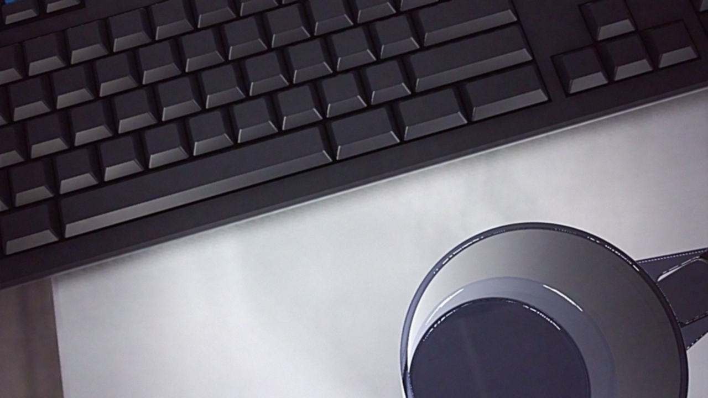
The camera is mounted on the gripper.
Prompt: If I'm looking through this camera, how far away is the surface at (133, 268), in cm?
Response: 31.4

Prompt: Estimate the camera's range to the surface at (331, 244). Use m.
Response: 0.314

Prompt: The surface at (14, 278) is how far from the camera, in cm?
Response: 30.1

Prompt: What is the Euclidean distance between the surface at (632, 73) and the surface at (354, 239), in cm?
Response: 12.9

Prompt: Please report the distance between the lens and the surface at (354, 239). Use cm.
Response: 31.4

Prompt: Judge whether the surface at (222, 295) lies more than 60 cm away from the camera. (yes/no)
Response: no

